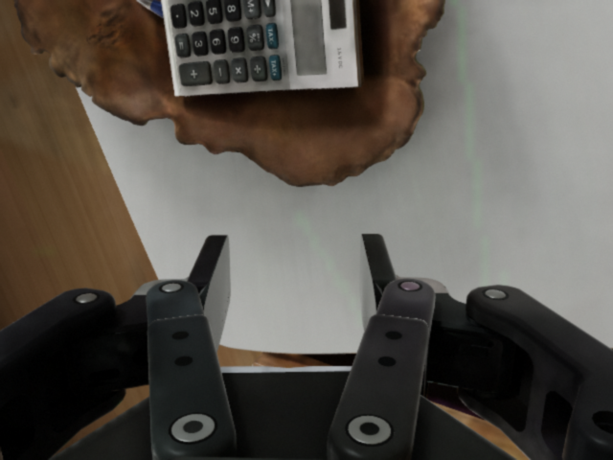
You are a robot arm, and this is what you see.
<question>Estimate how far from the lens the point at (x=125, y=339) is. Give it in mm. Just the number.</question>
<answer>131</answer>
<question>Could you estimate how far the point at (x=315, y=256) is from the camera? Give it in mm. Just the number.</question>
<answer>455</answer>
<question>I'm wondering how far the point at (x=592, y=204) is from the point at (x=34, y=227). Give it in mm. Just the number.</question>
<answer>1798</answer>
<question>Depth-wise, the point at (x=340, y=284) or the point at (x=592, y=204): which comes first?</question>
<answer>point at (x=592, y=204)</answer>
<question>The point at (x=364, y=133) and the point at (x=222, y=416): which one is nearer to the camera?</question>
<answer>point at (x=222, y=416)</answer>
<question>What's the distance from my viewpoint to the point at (x=34, y=227)? Give it in mm. Just the number.</question>
<answer>1837</answer>
<question>Not the pixel distance, the real one: how far is the point at (x=340, y=284) from the point at (x=315, y=256)? Give it in mm. Just the number.</question>
<answer>28</answer>
